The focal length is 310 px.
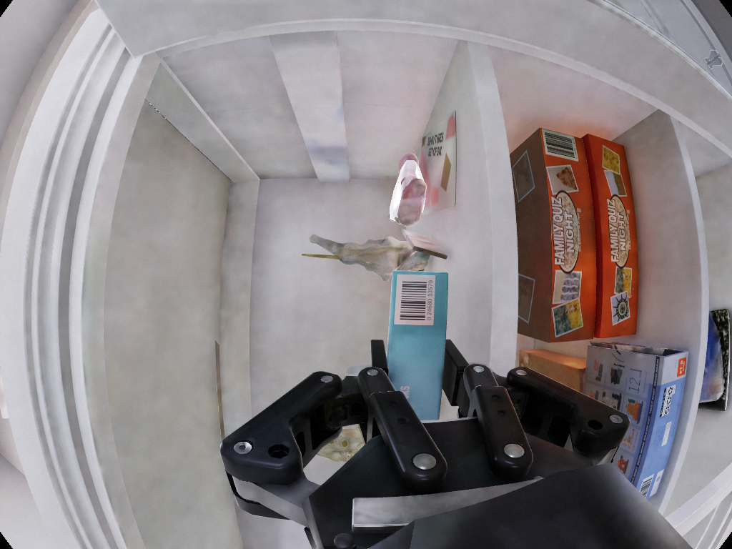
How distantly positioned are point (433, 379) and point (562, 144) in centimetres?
35.5

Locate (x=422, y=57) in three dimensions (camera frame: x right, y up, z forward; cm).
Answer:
(5.7, 21.8, 25.3)

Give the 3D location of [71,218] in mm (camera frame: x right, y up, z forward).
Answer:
(-221, 42, 153)

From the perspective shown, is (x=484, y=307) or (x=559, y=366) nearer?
(x=484, y=307)

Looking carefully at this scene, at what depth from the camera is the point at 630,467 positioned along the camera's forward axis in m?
0.208

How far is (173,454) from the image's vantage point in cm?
35.8

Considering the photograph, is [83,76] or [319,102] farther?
[319,102]

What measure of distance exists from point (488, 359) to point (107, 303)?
1.250ft

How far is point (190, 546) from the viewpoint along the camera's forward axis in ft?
1.062

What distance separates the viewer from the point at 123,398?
27.3 cm

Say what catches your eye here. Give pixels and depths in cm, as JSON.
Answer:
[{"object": "pointed ornament", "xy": [373, 259], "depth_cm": 40.1}, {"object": "marbled notebook", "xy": [712, 313], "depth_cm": 30.4}]

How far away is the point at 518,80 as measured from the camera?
26.4 centimetres

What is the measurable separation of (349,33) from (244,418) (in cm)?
66.3

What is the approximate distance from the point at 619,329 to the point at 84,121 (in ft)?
1.969

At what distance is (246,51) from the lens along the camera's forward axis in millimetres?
238

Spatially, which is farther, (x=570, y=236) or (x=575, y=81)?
(x=570, y=236)

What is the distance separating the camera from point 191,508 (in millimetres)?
368

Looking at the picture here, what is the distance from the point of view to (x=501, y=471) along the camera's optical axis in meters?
0.062
